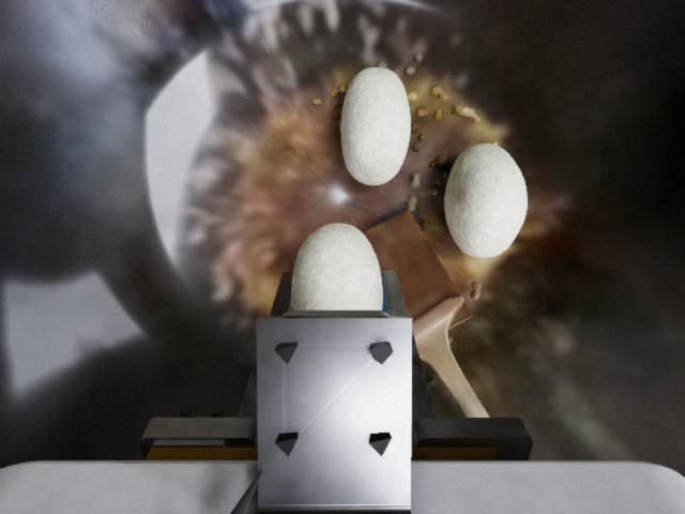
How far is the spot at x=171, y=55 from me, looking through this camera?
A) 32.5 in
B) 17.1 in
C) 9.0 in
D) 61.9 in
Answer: C) 9.0 in
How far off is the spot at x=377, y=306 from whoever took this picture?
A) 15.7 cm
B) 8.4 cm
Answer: A) 15.7 cm
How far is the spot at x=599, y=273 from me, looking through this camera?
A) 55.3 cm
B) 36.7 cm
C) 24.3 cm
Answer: C) 24.3 cm
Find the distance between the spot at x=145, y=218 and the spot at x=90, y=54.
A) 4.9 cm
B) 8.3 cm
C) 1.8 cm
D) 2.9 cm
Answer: B) 8.3 cm
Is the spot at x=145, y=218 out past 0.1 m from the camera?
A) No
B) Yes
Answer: B) Yes
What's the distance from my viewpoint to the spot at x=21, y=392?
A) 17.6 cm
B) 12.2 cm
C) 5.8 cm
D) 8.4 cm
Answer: A) 17.6 cm
